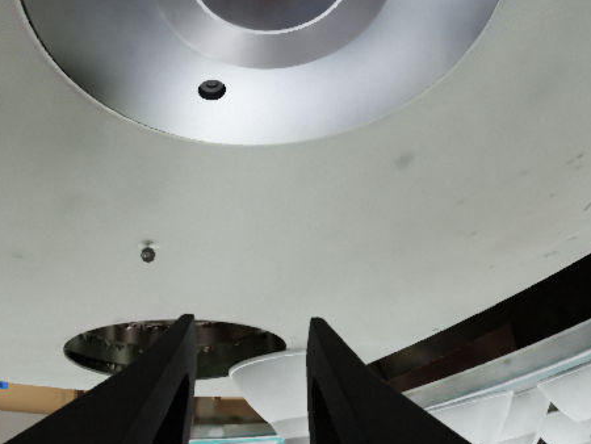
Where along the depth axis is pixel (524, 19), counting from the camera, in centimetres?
11.0
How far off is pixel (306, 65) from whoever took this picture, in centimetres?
11.8
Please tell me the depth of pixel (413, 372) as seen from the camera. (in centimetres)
53.8
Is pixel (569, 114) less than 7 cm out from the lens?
No
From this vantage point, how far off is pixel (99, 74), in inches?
4.3
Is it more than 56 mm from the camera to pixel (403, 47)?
Yes
